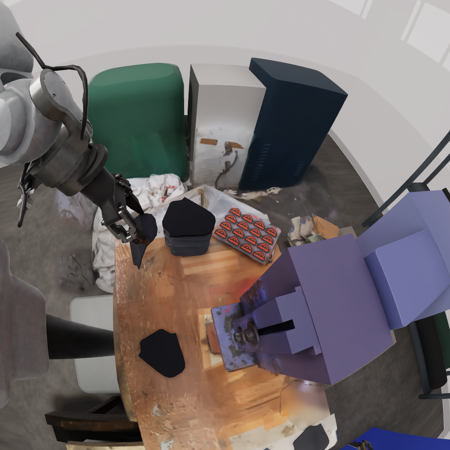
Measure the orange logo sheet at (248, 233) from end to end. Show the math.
True size: about 18.0 cm
Opposite edges: (221, 218), (273, 247)
Apparent size = sqrt((273 - 221)^2 + (247 - 218)^2) = 60 px
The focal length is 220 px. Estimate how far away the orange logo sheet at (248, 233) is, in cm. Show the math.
Distance from the camera = focal length * true size / apparent size = 220 * 18.0 / 60 = 66.0 cm
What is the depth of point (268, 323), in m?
0.189
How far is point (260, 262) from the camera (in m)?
0.613
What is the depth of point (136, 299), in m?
0.516
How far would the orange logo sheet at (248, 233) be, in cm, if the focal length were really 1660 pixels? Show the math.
Distance from the camera = focal length * true size / apparent size = 1660 * 18.0 / 60 = 498.0 cm
